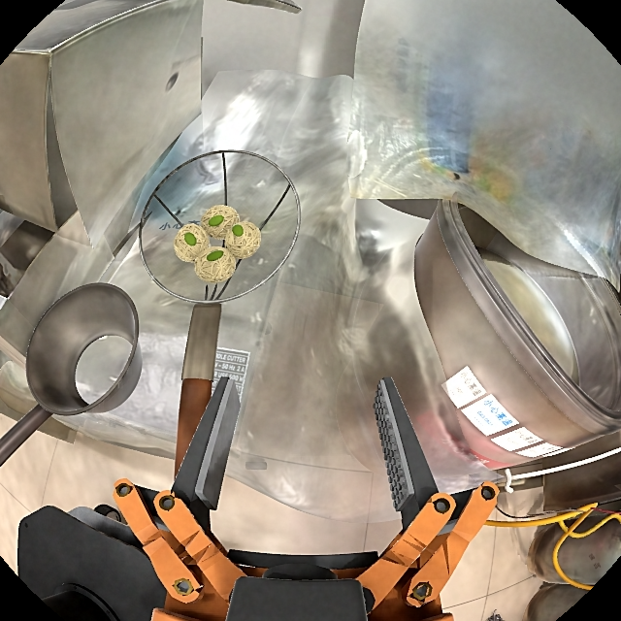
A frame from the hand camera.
| the yellow gas hose seen at <502, 524> depth estimate | 0.44m |
| the pale noodles seen at <230, 212> depth estimate | 0.36m |
| pixel <398, 529> depth estimate | 0.70m |
| the long handled ladle seen at <57, 347> depth estimate | 0.23m |
| pixel <496, 244> depth estimate | 0.57m |
